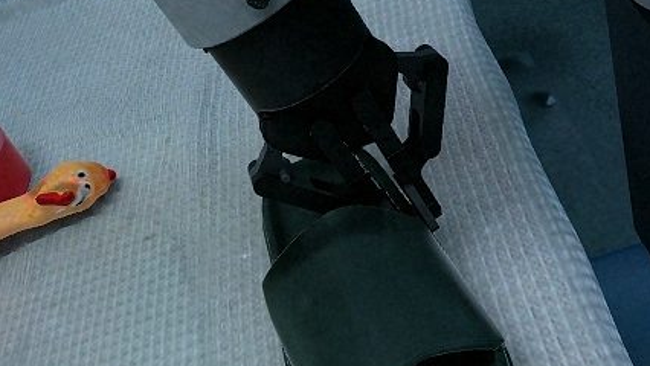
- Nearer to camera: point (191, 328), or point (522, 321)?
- point (522, 321)
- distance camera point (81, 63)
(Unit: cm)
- 87.1 centimeters
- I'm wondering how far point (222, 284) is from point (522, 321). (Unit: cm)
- 20.6 centimeters
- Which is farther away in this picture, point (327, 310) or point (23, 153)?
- point (23, 153)
